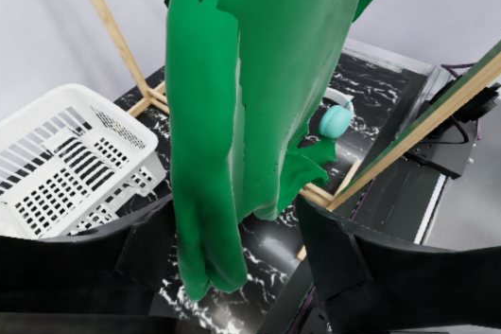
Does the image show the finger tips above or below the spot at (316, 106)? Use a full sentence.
The finger tips appear below the spot at (316, 106) in the image.

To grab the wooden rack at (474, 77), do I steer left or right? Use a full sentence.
Relative to my fingers, the wooden rack at (474, 77) is on my right.

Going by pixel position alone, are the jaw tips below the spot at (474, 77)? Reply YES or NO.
YES.

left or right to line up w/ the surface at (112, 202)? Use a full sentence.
With the gripper as reference, the surface at (112, 202) sits to the left.

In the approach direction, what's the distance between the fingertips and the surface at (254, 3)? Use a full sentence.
Along the gripper's pointing direction, the surface at (254, 3) lies ahead of the fingertips by 1.4 centimetres.

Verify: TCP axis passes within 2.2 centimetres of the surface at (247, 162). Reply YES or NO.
YES

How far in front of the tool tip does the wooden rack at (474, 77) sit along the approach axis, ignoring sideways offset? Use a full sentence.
The remaining forward travel before the fingers are even with the wooden rack at (474, 77) is 8.2 centimetres.

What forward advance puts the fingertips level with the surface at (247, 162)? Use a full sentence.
The surface at (247, 162) lies ahead of the gripper tips, along the gripper axis, by 2.2 centimetres.

